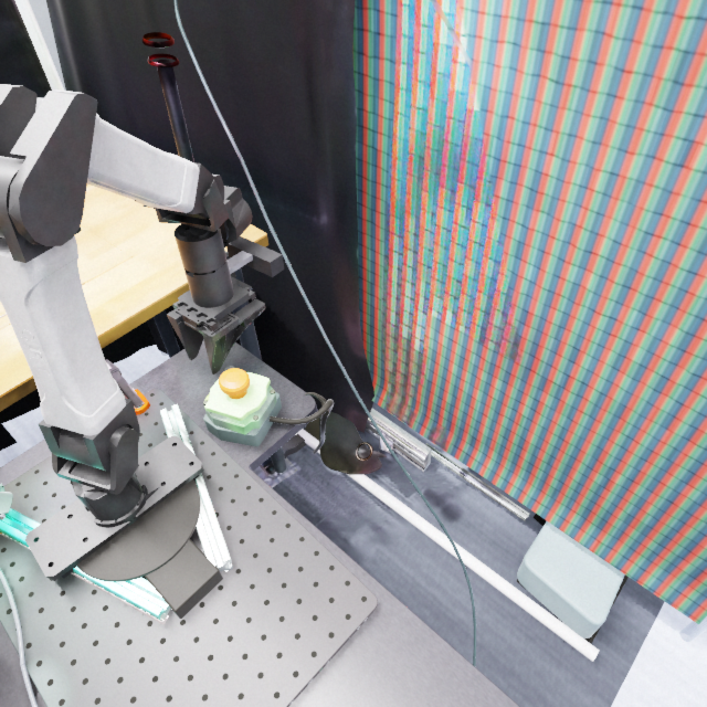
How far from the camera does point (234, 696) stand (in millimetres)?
552

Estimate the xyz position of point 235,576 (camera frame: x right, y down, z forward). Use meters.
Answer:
(-0.135, 0.255, 0.635)

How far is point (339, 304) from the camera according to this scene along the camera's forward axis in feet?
4.563

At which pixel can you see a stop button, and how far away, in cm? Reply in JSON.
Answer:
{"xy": [249, 403], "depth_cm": 74.5}

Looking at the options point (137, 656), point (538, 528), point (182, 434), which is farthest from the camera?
point (538, 528)

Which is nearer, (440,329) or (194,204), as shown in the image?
(194,204)

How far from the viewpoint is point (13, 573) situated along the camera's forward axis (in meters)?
0.646

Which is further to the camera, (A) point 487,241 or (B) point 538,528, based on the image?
(B) point 538,528

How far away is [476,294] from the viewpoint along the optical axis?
3.812ft

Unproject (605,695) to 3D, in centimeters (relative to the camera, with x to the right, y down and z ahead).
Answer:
(58.2, 78.8, 127.7)

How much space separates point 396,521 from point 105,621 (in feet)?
3.520

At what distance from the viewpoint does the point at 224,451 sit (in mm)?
752

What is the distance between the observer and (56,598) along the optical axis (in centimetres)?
62.5

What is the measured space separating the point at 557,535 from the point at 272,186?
109.8cm

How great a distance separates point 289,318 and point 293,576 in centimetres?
97.0

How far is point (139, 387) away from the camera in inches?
33.56

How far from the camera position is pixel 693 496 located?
1.061 metres

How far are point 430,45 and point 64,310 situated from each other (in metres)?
0.754
